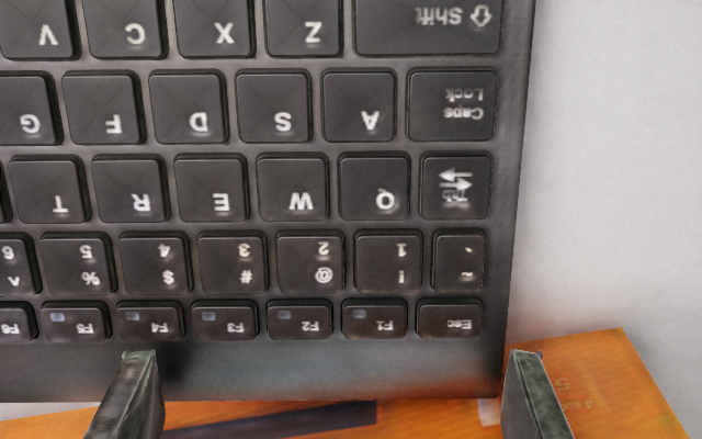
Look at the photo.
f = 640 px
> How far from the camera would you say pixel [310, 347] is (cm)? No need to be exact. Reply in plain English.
16 cm.
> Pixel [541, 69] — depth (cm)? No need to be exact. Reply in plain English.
Pixel [541, 69] sits about 15 cm away.
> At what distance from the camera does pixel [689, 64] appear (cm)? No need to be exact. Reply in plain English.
15 cm or so.
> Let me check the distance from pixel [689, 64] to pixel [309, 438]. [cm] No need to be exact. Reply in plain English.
I get 13 cm.
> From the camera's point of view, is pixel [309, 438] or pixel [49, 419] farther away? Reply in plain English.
It would be pixel [49, 419].
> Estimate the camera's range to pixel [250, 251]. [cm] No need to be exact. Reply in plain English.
I'd say 15 cm.
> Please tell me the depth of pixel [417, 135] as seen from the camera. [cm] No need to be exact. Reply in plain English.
Looks like 14 cm.
